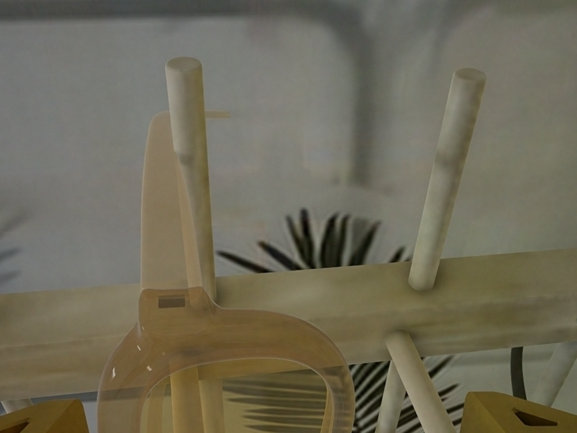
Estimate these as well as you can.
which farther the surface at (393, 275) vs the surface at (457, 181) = surface at (393, 275)
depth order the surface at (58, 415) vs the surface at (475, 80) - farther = surface at (475, 80)
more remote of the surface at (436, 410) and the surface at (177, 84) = surface at (436, 410)
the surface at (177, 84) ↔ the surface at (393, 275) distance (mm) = 92
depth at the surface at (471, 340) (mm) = 179
